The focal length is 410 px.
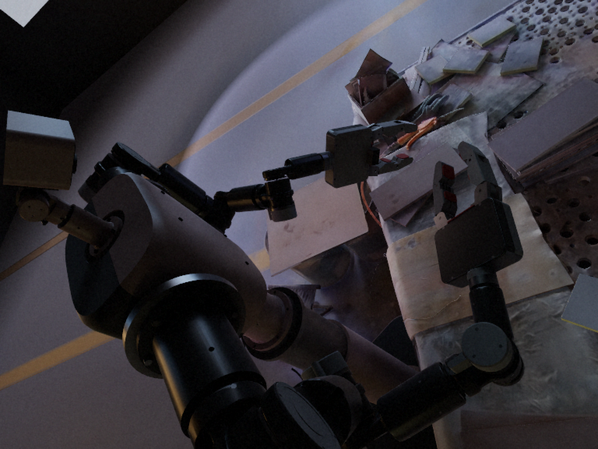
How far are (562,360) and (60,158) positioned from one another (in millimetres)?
929

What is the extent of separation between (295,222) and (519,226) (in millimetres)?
1178

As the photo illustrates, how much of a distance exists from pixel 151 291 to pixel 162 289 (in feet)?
0.052

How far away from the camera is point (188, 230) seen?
605 mm

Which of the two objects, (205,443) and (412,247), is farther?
(412,247)

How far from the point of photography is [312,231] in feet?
6.315

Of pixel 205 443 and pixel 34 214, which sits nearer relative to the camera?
pixel 205 443

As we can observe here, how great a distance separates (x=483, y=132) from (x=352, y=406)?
989mm

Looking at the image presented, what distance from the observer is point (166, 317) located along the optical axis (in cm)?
51.6

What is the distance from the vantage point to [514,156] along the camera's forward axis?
1.020m

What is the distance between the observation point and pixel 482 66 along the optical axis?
134.5 centimetres

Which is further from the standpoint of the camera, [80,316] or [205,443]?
[80,316]

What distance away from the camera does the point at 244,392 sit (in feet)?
1.395

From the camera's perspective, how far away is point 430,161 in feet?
3.939

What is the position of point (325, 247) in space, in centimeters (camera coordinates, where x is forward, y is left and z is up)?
(183.3, -11.7, -10.3)

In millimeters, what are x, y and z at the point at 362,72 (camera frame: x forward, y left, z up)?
(1469, -228, 545)

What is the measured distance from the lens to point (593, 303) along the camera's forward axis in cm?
75.8

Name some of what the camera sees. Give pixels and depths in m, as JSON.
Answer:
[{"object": "grey square slab", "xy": [432, 72], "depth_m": 1.435}, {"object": "flat rectangular slab", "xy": [580, 99], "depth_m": 0.992}]
